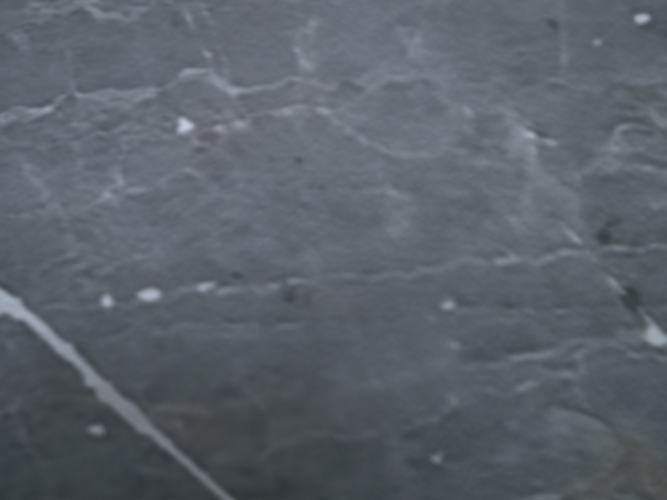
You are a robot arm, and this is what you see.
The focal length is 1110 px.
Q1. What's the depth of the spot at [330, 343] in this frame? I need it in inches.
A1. 7.7 inches.

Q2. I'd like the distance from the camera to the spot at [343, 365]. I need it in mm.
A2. 193 millimetres.

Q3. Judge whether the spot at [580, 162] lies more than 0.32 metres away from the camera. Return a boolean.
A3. False

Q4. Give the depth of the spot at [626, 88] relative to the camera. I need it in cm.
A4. 22.2 centimetres.

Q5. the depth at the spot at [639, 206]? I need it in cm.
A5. 21.1 centimetres.

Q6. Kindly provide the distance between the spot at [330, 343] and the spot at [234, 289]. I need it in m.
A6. 0.020 metres.

